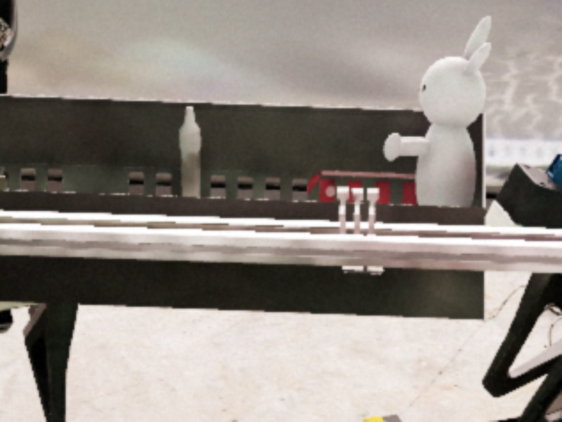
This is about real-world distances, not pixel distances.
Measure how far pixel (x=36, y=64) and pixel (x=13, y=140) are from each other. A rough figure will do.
about 90 cm
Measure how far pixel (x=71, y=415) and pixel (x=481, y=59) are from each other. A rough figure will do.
about 61 cm
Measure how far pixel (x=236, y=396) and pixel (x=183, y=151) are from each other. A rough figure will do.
about 54 cm
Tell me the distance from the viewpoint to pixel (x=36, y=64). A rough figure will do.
about 300 cm
